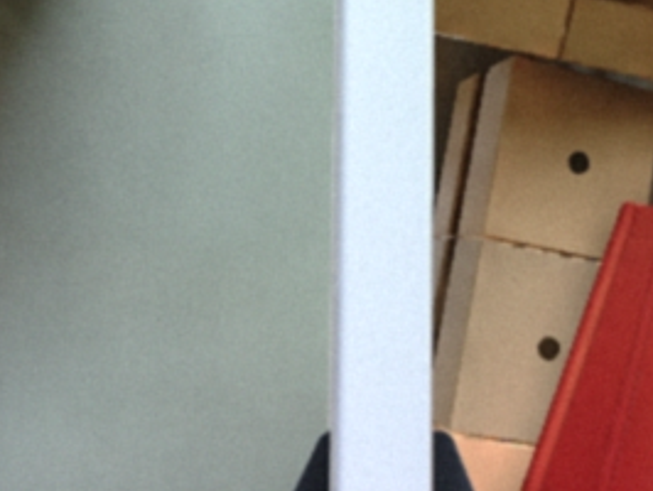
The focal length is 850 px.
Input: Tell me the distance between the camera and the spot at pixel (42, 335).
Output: approx. 0.293 metres
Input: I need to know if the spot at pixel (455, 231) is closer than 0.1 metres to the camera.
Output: no
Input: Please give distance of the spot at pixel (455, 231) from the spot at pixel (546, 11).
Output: approx. 0.049 metres
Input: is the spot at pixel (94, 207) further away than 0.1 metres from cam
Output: yes
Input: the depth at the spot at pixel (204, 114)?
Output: approx. 0.302 metres
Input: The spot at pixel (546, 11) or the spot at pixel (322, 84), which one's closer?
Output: the spot at pixel (546, 11)
